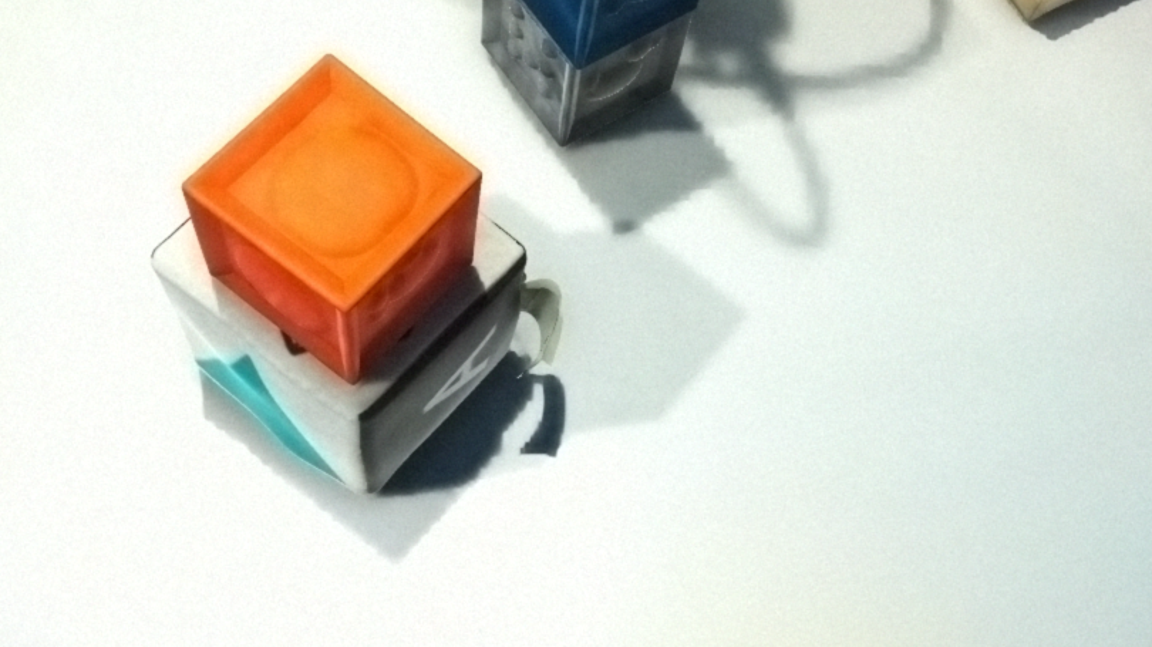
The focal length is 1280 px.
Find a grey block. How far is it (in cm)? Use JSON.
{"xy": [593, 91], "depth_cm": 47.3}
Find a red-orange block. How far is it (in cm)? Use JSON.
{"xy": [275, 226], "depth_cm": 32.6}
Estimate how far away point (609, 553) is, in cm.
44.9
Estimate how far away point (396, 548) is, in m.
0.43
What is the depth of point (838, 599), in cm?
46.2
